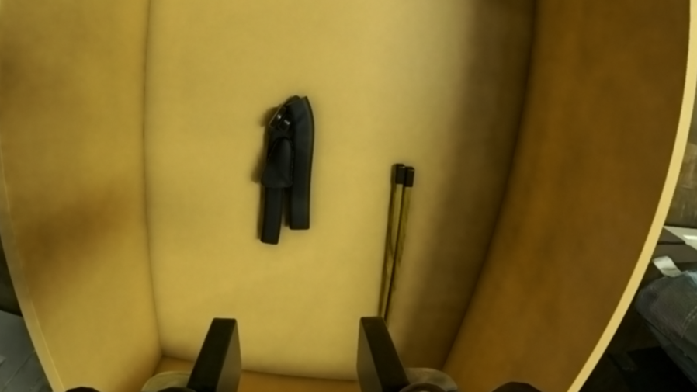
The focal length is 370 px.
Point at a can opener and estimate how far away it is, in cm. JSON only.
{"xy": [287, 169], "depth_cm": 30.9}
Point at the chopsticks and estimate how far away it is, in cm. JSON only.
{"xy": [407, 184], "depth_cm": 32.0}
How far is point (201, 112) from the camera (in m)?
0.319
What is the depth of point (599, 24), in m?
0.188
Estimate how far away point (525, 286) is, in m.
0.267
